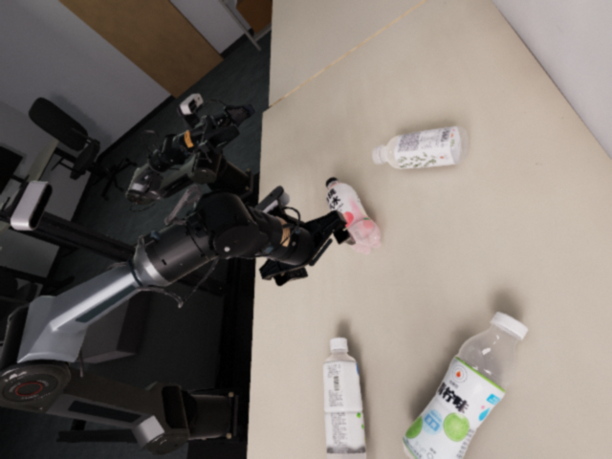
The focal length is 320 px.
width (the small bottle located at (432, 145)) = 0.07 metres
